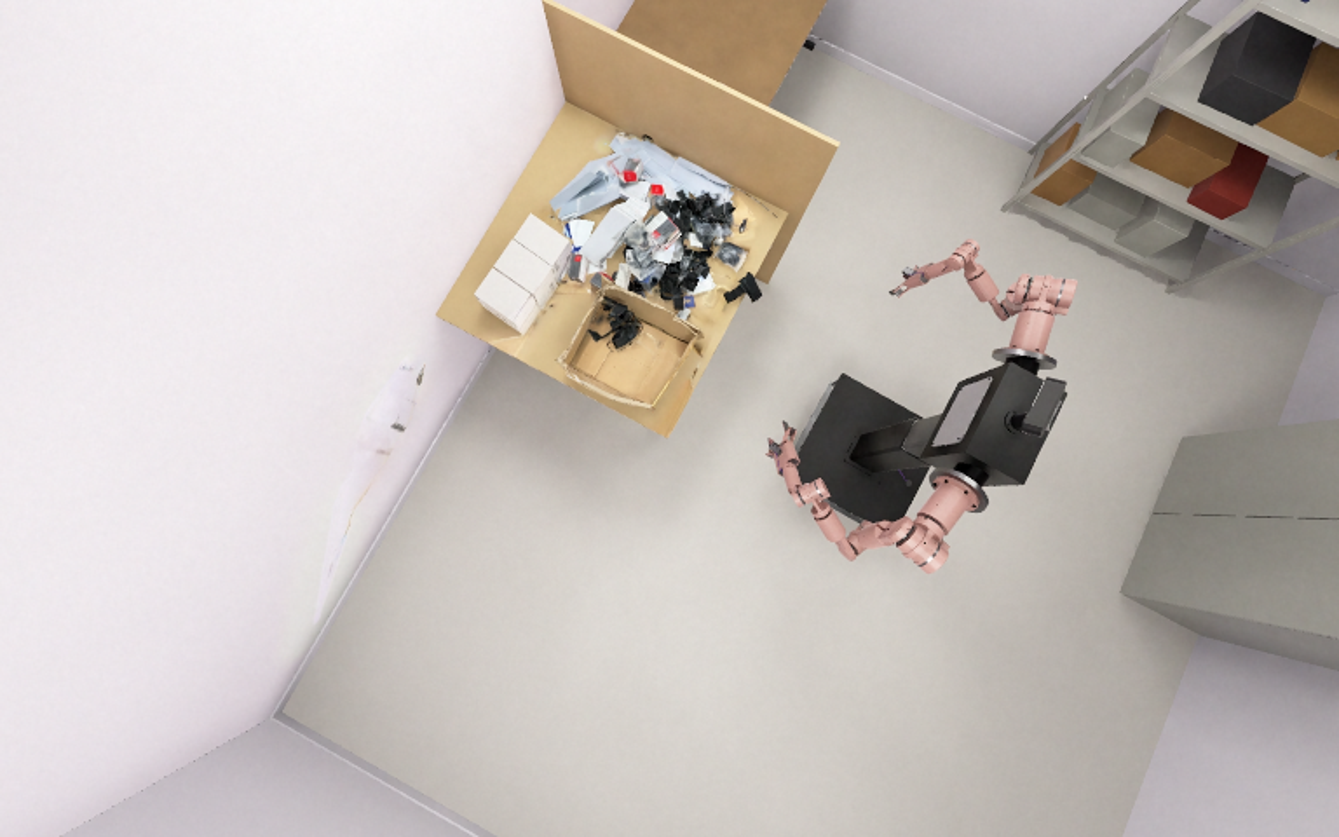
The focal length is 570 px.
Any idea how wide the large brown cardboard box at (644, 356) is in cm?
42 centimeters
Next, the distance between the white box at (527, 279) and the grey mailer bag at (579, 197). I need it in cm.
45 centimeters
